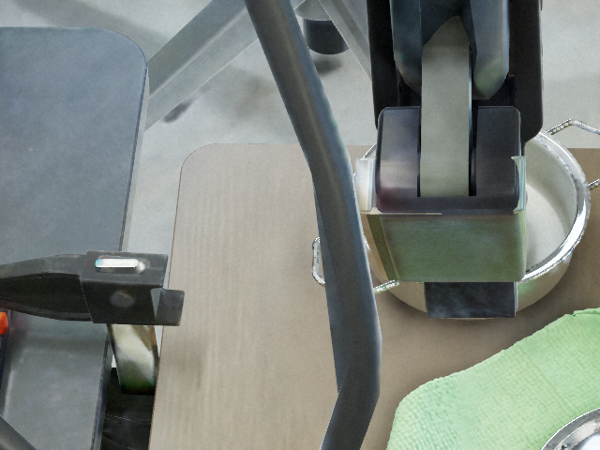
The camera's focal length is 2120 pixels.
Input: Of pixel (197, 255) and pixel (393, 182), which is a longer way from the camera?
Output: Depth comparison of pixel (197, 255) and pixel (393, 182): the farther is pixel (197, 255).
Input: How far from the camera would you say pixel (67, 85) is? Roughly is fine.
Output: From the viewpoint of this photo, pixel (67, 85) is 0.95m away.
Input: Estimate the camera's range to pixel (44, 120). Roughly is fine.
Output: The depth at pixel (44, 120) is 0.94m.
